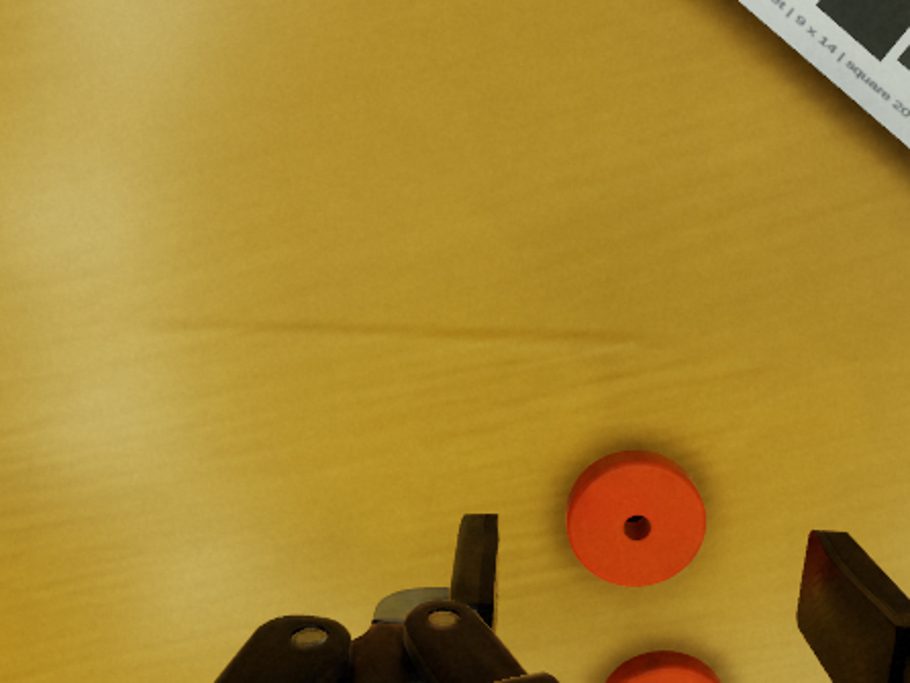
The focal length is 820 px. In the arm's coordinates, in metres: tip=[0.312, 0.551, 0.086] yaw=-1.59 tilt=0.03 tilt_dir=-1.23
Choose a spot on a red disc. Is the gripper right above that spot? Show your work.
Red disc: pixel (627, 482)
Spot straight below the gripper: (613, 477)
Error right in the picture ≈ 0.004 m
Error up in the picture ≈ -0.001 m
Picture right, in the arm's axes = (cos(yaw), sin(yaw)) = (cos(-1.59), sin(-1.59)) = (-0.019, -1.000)
Picture up, in the arm's axes = (-sin(yaw), cos(yaw)) = (1.000, -0.019)
Move = error right × picture right + error up × picture up = 0.004 × (-0.019, -1.000) + (-0.001) × (1.000, -0.019) = (-0.001, -0.004) m
Goal = tip + move = (0.312, 0.551) + (-0.001, -0.004) = (0.311, 0.547) m
Length of the move = √((-0.001)² + (-0.004)²) = 0.004 m
Lined up (within 0.02 m)? 0.004 < 0.02, so yes
